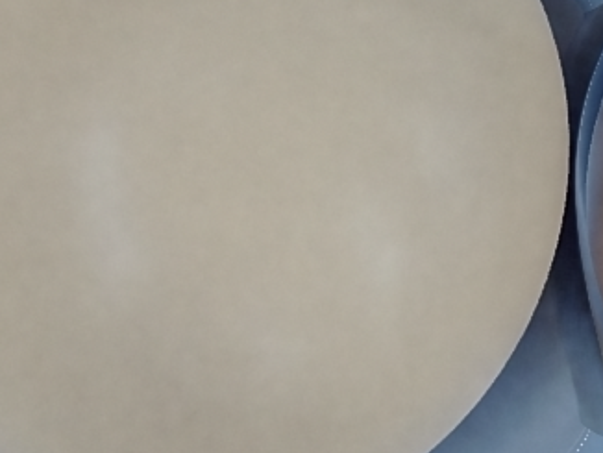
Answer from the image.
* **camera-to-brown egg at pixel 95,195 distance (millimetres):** 51
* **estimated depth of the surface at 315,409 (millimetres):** 56
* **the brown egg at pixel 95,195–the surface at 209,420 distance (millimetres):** 13
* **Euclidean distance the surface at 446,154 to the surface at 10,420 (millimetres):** 27
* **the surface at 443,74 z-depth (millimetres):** 52
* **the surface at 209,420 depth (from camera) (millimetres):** 56
